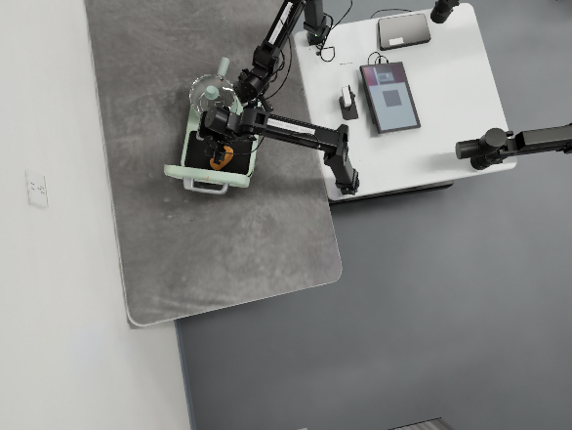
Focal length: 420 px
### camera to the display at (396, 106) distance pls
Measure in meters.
1.55

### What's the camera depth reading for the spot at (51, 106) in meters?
1.20

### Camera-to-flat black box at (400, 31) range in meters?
1.62

